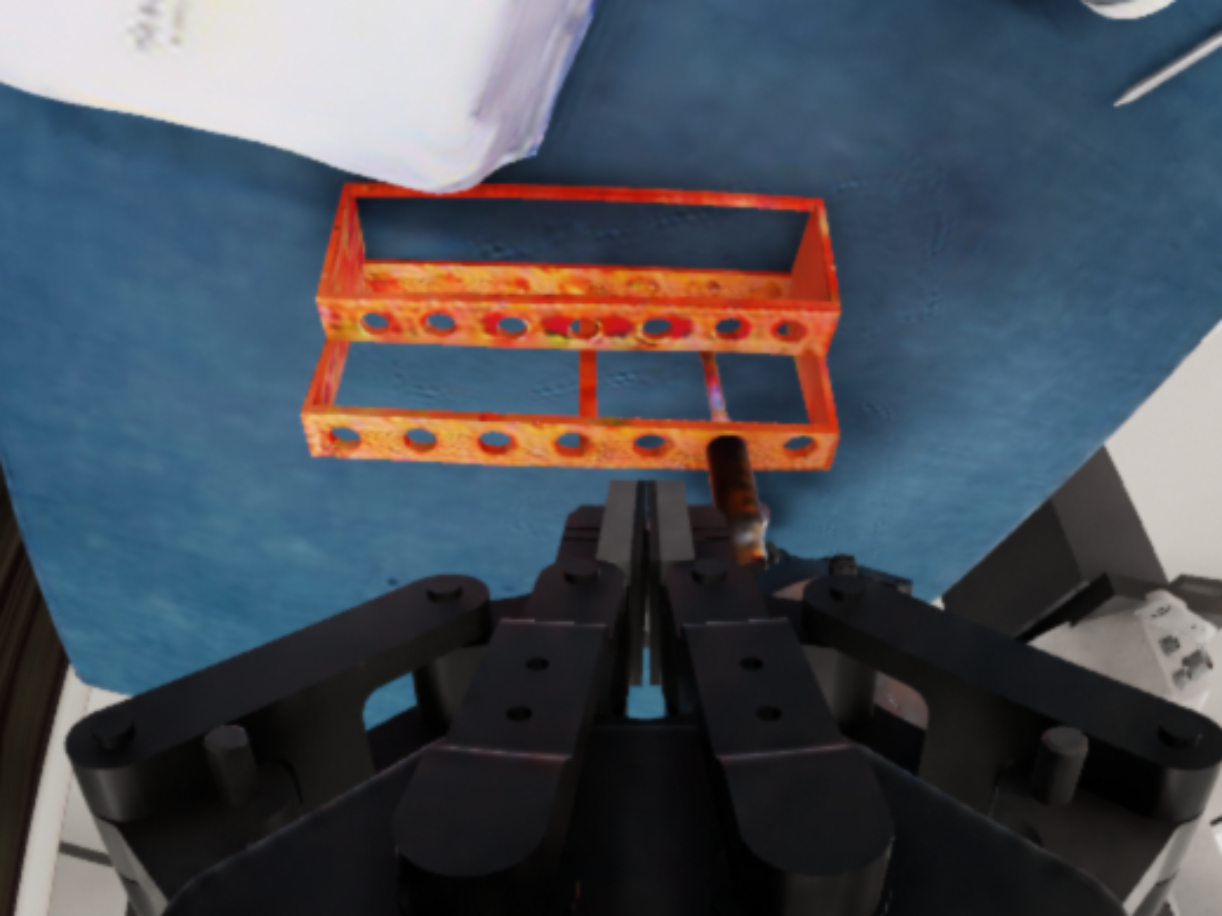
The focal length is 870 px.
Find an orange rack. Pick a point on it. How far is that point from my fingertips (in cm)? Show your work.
Where the fingertips would meet: at (647, 543), depth ≈ 15.5 cm
Orange rack: at (613, 286), depth ≈ 34.6 cm
Forward = object depth - fingertip depth = 34.6 - 15.5 = 19.1 cm
Right of the fingertips ≈ -1.6 cm
Down from the fingertips ≈ -6.5 cm
Total distance = √(forward² + right² + down²) = √(19.1² + (-1.6)² + (-6.5)²) = 20.2 cm
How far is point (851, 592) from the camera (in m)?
0.108
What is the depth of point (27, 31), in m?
0.189
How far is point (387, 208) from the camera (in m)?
0.315
